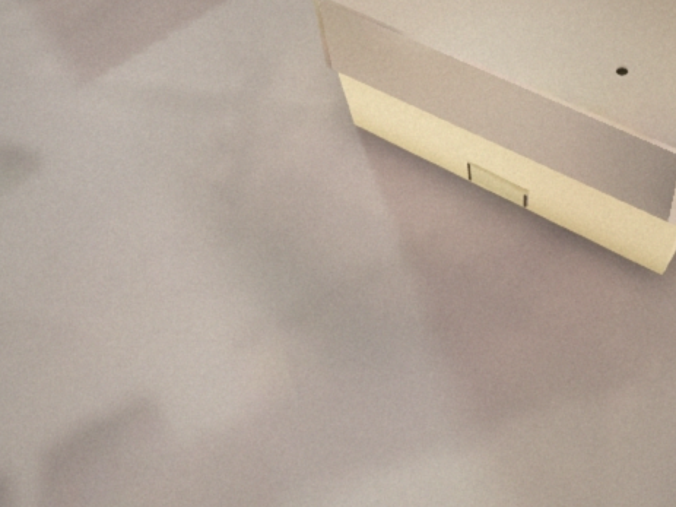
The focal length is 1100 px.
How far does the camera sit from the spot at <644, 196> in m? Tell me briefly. The distance between the lens and the spot at <644, 196> is 0.284 m.
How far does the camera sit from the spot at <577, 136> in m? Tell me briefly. The distance between the lens and the spot at <577, 136> is 0.278 m.
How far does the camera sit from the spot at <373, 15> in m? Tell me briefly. The distance between the lens and the spot at <373, 15> is 0.286 m.
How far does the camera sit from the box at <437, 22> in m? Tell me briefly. The distance between the lens and the box at <437, 22> is 0.283 m.
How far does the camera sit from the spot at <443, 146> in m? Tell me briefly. The distance between the lens and the spot at <443, 146> is 0.332 m.
